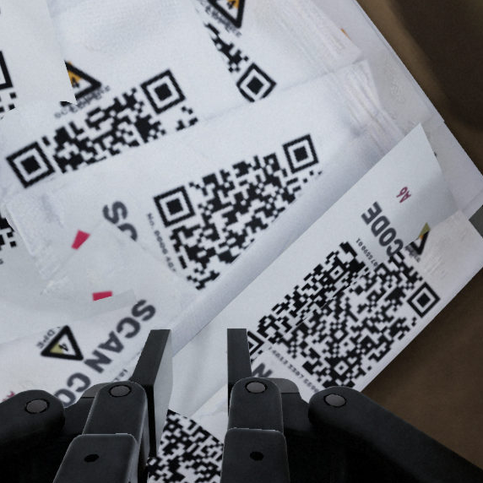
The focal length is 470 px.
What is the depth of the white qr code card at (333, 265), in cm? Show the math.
Physical size ≈ 14.8 cm
Edges: (178, 413), (439, 165)
Size in the image = √((439 − 178)² + (413 − 165)²) = 360 px
Distance = focal length × physical size / size in the image = 470 × 14.8 / 360 = 19.3 cm
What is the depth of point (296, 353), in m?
0.205
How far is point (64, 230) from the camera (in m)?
0.171
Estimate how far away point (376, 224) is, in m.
0.192
